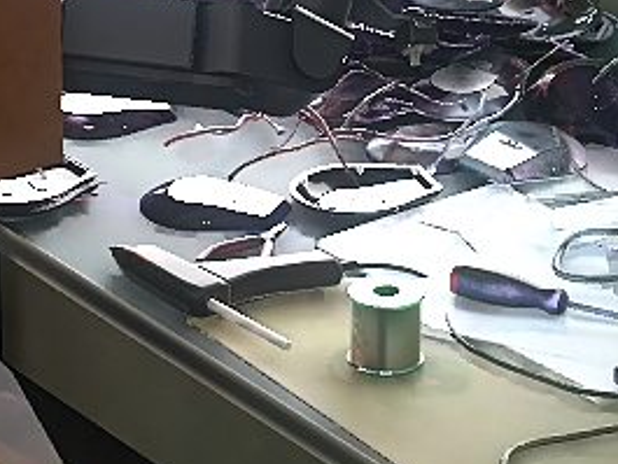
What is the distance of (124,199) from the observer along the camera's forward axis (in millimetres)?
3494

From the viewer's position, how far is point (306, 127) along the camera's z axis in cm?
363.5

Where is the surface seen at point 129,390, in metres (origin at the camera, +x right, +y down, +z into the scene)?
(-0.194, 0.172, 4.737)

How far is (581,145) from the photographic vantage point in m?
3.58

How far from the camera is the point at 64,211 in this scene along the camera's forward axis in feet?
11.39

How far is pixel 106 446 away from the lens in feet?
15.63

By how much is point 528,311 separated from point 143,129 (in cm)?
47.6

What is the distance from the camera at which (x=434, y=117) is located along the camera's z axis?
3.59 metres

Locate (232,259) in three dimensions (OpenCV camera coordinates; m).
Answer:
(-0.060, 0.022, 3.387)

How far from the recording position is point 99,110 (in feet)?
11.89

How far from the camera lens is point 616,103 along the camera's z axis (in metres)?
3.61

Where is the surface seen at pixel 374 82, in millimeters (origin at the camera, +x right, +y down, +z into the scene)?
(55, -125, 3660)

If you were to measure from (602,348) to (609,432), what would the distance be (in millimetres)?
139

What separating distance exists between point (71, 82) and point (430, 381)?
0.37m

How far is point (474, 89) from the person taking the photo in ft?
11.80
